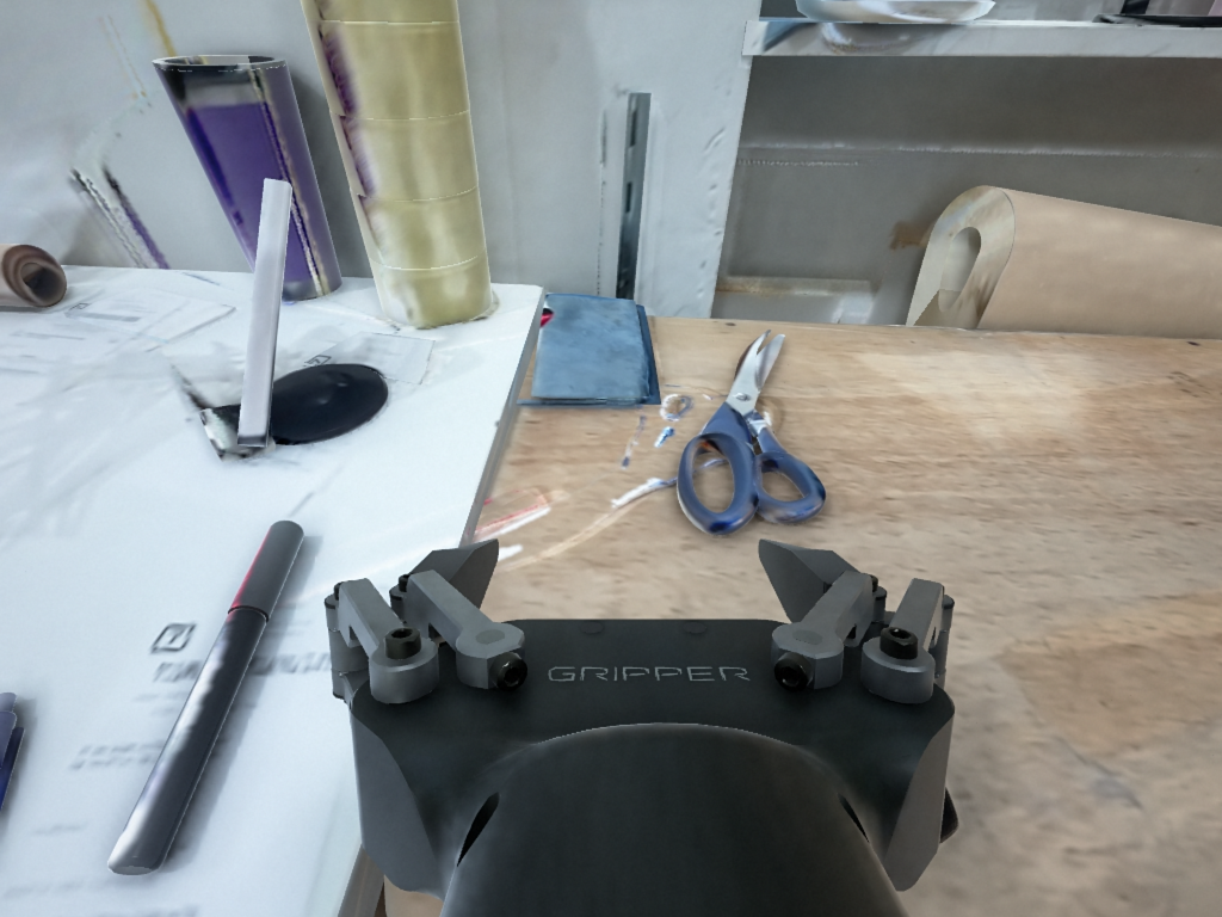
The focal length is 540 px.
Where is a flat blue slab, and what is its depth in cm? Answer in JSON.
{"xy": [572, 367], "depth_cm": 38.0}
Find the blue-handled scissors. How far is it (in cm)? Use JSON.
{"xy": [727, 434], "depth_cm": 32.6}
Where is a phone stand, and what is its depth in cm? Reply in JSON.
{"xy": [319, 400], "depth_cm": 34.9}
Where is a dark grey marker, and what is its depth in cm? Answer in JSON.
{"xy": [183, 752], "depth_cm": 18.0}
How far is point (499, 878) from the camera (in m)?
0.05
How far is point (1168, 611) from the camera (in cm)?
25.2
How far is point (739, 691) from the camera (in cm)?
8.4
